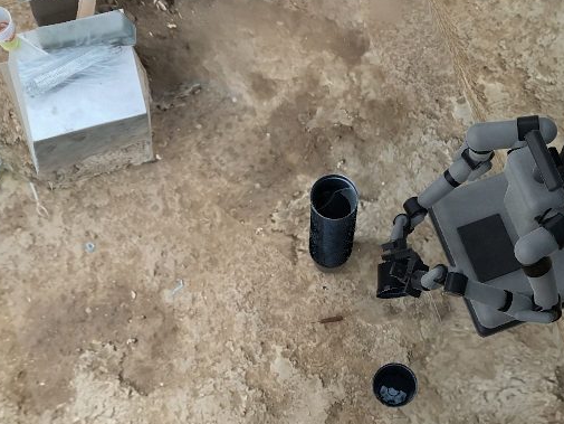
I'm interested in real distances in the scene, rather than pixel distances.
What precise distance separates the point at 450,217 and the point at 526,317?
23.18 inches

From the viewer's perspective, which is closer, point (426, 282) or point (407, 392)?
point (426, 282)

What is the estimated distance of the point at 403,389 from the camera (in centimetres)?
466.4

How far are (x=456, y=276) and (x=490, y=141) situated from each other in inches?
15.79

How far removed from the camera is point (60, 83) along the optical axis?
4.66 meters

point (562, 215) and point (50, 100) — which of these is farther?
point (50, 100)

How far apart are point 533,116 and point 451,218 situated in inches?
25.70

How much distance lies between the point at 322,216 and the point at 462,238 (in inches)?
22.30

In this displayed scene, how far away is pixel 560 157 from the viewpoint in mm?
3890

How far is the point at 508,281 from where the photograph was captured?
179.39 inches

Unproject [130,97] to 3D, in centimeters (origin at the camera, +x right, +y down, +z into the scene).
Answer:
(-49.5, -37.1, 463.9)

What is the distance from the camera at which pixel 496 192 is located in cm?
464.9

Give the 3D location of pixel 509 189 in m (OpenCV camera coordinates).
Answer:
(0.682, -0.067, 4.258)

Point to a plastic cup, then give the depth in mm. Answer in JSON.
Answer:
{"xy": [1, 34], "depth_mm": 4528}

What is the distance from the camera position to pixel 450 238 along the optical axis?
181.95 inches

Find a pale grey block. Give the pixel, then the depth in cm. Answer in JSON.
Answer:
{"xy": [117, 33], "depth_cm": 468.5}

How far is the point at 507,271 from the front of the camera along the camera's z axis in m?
4.56

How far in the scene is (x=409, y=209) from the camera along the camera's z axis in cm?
449.4

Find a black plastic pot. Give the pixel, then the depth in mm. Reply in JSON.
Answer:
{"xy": [393, 379], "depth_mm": 4676}
